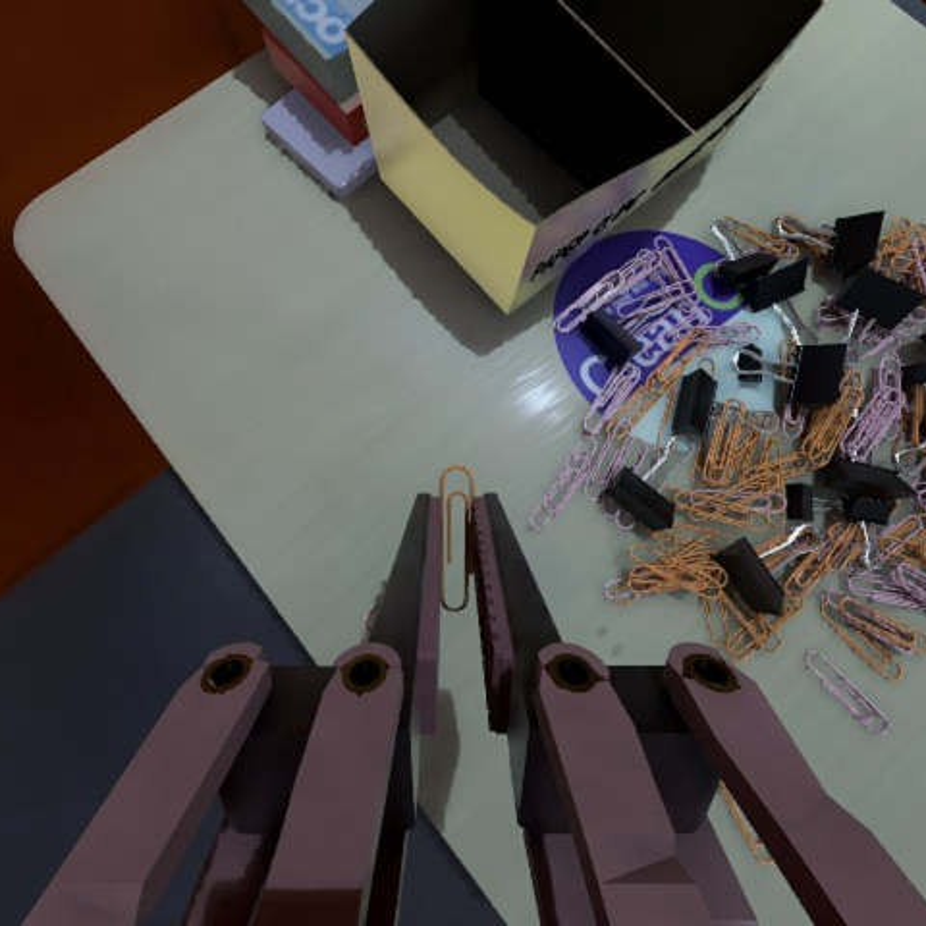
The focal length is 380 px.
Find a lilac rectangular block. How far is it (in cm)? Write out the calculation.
Pixel: (340, 176)
Opposite edges: (280, 99), (366, 179)
Apparent size = sqrt((366 - 280)^2 + (179 - 99)^2) = 117 px
True size: about 7.7 cm
Distance from the camera = focal length * true size / apparent size = 380 * 7.7 / 117 = 25.0 cm
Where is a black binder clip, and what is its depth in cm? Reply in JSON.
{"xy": [761, 288], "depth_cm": 21.2}
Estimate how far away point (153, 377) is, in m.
0.218
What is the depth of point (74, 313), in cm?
22.5
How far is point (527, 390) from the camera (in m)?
0.214
